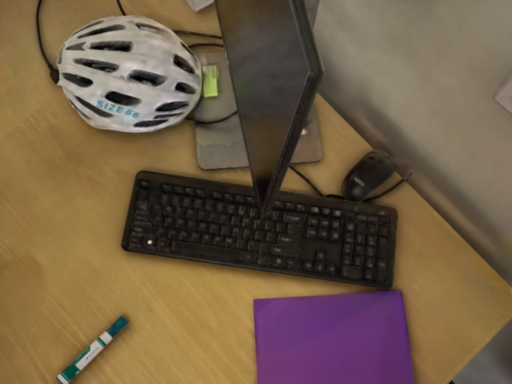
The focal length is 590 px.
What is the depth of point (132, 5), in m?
1.173
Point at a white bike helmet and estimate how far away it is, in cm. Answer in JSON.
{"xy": [113, 51], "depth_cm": 97.9}
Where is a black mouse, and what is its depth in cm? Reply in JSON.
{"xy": [369, 169], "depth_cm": 101.8}
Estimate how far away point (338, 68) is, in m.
1.153
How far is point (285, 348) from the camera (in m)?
0.930
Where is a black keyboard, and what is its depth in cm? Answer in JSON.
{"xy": [206, 228], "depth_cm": 98.0}
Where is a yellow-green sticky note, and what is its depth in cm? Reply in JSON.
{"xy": [211, 81], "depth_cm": 109.9}
